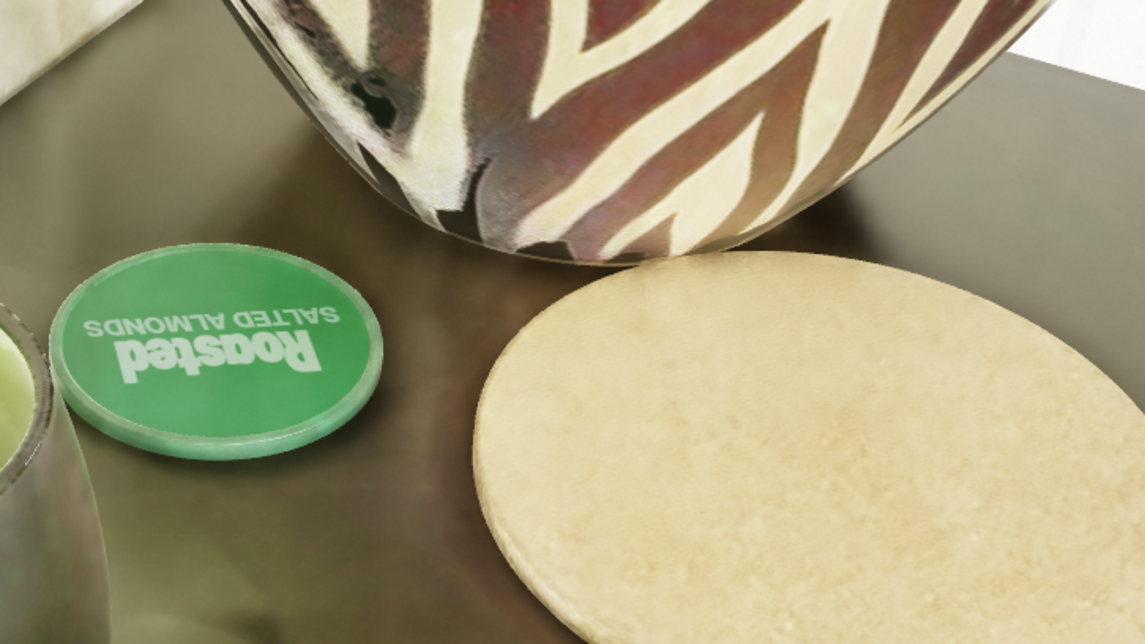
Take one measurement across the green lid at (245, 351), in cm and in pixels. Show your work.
Real size ≈ 8.7 cm
Edges: (49, 351), (383, 351)
Size in pixels = 383 − 49 = 334 px
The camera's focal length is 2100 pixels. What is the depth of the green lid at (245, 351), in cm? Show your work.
Depth = focal length × real size ÷ size in pixels = 2100 × 8.7 ÷ 334 = 54.7 cm
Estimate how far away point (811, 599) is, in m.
0.494
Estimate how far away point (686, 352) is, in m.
0.563
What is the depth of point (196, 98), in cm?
65.7
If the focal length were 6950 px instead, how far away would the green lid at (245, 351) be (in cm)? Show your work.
Depth = focal length × real size ÷ size in pixels = 6950 × 8.7 ÷ 334 = 181.0 cm
